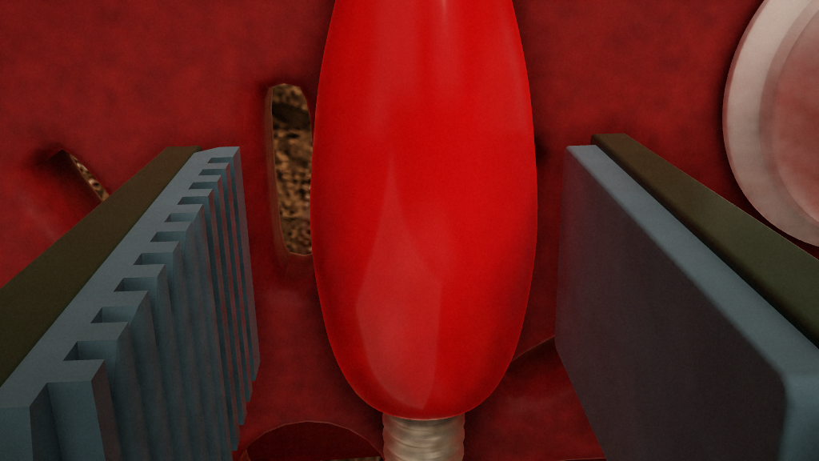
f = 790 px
Getting the TCP in line with pixel 162,30 takes 2.6 cm left and 2.1 cm up.
Seen from the hand camera, aiming at pixel 655,10 calls for a shift up.
Relative to the gripper, pixel 655,10 is on the right.
Looking down the gripper's axis, the fingertips are behind pixel 655,10 by 1.5 cm.
